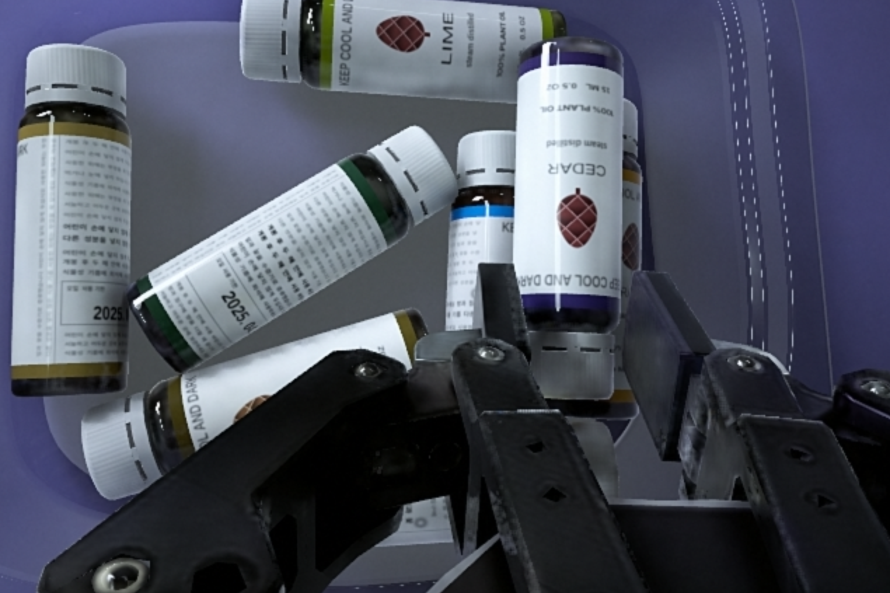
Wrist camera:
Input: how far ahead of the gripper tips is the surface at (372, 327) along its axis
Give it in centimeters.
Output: ~1.4 centimeters
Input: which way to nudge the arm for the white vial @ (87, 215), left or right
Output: left
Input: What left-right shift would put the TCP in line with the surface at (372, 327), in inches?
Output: left: 1.7 inches
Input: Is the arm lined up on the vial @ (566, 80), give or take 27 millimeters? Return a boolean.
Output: false
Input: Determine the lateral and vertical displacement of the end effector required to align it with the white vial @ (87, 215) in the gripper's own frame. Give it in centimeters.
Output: left: 10.3 centimeters, then up: 1.6 centimeters
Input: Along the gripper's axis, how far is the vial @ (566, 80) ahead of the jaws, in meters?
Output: ~0.022 meters
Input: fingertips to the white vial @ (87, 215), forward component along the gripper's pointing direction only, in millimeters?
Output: ~15 millimeters
